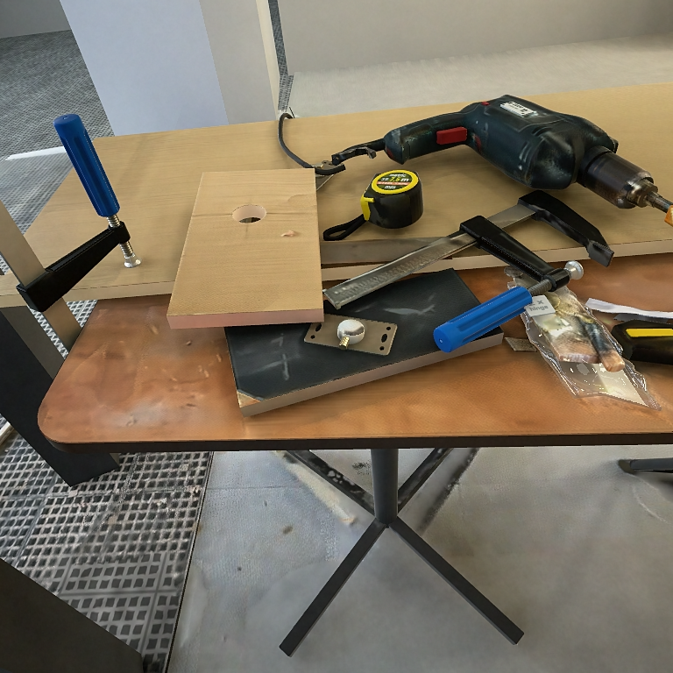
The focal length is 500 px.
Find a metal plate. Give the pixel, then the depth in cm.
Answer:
(345, 329), 45.1 cm

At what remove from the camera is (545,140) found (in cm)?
56.2

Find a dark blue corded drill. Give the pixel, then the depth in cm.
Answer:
(533, 158), 56.8 cm

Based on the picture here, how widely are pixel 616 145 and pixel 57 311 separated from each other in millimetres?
633

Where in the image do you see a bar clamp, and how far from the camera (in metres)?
(72, 267), 0.499 metres

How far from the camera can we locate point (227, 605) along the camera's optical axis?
3.504 feet

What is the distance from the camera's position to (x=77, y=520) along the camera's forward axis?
1248mm

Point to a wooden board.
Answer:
(285, 254)

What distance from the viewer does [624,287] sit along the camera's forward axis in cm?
50.6

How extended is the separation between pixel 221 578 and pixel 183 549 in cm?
11.7

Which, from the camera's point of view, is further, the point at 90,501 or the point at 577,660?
the point at 90,501

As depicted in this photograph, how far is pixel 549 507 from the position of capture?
1.167m

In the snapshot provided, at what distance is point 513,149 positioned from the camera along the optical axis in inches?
23.37

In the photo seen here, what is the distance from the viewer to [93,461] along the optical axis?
1289mm

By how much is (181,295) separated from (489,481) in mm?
995

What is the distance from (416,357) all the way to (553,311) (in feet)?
0.426

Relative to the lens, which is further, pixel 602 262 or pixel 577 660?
pixel 577 660

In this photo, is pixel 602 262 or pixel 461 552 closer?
pixel 602 262

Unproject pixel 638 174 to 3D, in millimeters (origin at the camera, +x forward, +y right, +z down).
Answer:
(521, 314, -168)

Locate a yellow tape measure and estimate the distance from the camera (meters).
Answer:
[386, 198], 0.542 meters

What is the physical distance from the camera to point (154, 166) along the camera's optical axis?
75.1 cm

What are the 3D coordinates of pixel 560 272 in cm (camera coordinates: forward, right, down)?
(47.3, 21.1, -6.1)
